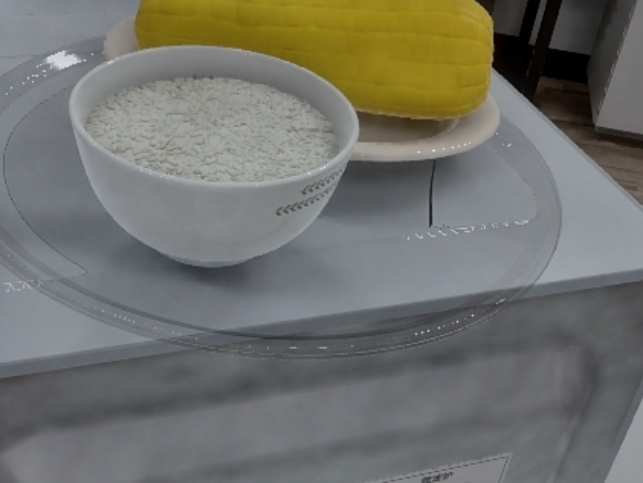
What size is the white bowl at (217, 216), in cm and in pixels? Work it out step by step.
Actual span ≈ 8.8 cm
Edges: (81, 156), (349, 156)
Apparent span = 349 − 81 = 268 px
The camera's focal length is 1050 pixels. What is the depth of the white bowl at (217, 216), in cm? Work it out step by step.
Depth = focal length × actual span ÷ apparent span = 1050 × 8.8 ÷ 268 = 34.5 cm
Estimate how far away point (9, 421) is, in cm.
35.8
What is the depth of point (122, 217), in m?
0.352
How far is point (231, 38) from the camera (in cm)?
44.6
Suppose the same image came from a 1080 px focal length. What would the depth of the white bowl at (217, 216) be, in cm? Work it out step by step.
Depth = focal length × actual span ÷ apparent span = 1080 × 8.8 ÷ 268 = 35.5 cm
